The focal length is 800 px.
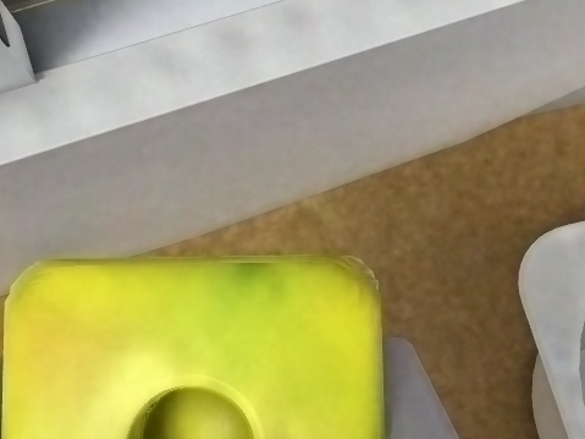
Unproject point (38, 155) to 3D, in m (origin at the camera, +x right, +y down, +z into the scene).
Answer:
(-0.061, -0.015, 0.191)

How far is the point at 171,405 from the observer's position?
0.269 feet

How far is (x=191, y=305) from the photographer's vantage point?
0.245ft

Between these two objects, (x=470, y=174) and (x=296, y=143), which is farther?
(x=470, y=174)

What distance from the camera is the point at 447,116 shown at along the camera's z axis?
33.2 centimetres

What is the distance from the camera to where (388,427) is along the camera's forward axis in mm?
78

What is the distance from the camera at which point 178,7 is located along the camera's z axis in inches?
7.82

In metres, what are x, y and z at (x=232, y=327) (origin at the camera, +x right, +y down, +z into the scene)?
(-0.006, 0.010, 0.074)

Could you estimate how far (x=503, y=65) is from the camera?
26.6 centimetres

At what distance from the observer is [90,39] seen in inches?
7.73

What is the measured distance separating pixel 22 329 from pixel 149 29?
0.136 metres

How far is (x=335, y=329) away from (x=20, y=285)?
3.1cm

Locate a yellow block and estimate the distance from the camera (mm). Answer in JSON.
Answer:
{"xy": [254, 434], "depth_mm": 73}

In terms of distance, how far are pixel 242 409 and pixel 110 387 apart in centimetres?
1.2

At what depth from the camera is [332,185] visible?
42.2cm

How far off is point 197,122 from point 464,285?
256mm
